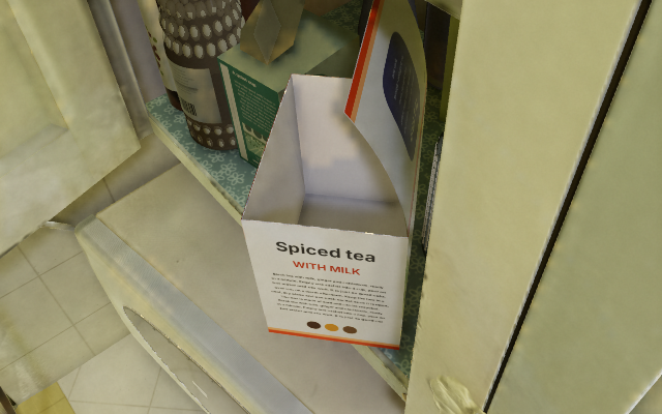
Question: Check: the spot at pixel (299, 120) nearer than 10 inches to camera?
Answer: No

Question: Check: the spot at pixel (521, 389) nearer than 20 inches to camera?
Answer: Yes

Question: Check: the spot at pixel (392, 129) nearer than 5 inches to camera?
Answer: No

